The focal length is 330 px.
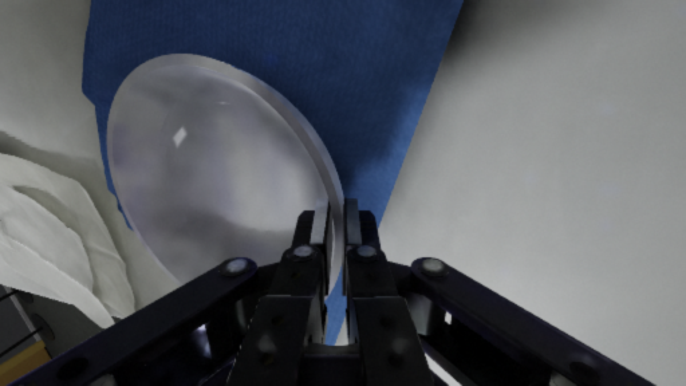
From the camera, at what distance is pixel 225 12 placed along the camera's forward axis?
157 mm

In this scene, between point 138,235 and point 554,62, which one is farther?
point 138,235

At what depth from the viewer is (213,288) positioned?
0.272 feet

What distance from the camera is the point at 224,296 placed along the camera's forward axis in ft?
0.269

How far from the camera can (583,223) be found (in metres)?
0.133

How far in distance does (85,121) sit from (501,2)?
11.20 inches

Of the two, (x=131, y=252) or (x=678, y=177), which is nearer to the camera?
(x=678, y=177)

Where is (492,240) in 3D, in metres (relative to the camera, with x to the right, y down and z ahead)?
(0.070, 0.022, 0.152)

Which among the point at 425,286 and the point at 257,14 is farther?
the point at 257,14

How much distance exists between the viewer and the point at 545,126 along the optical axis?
0.414ft

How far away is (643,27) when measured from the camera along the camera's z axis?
10.5cm

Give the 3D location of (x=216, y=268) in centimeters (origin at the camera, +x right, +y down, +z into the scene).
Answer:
(-3.5, 2.1, 9.0)

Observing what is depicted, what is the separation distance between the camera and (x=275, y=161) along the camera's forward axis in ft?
0.541

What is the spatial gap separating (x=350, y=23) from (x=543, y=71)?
0.249 feet

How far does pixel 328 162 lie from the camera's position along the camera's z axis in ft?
0.404

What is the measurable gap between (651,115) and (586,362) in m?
0.097

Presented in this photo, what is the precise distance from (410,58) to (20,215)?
1.409 ft
